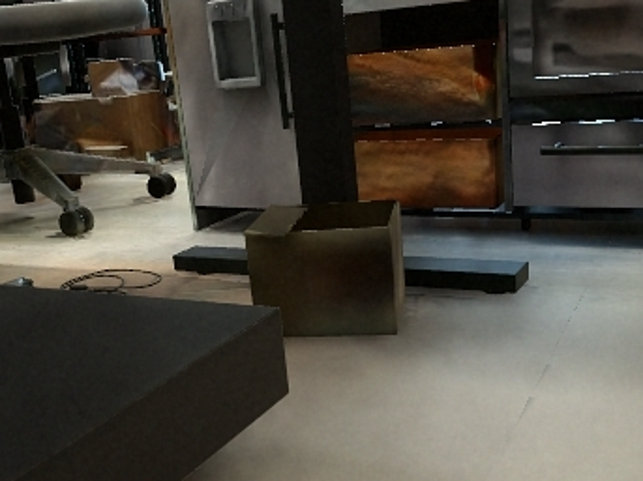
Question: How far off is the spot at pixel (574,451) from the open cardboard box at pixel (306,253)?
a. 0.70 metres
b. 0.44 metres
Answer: b

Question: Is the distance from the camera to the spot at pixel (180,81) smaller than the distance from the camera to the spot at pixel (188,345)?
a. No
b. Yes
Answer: a

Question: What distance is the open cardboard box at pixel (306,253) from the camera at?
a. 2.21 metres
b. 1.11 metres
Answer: b

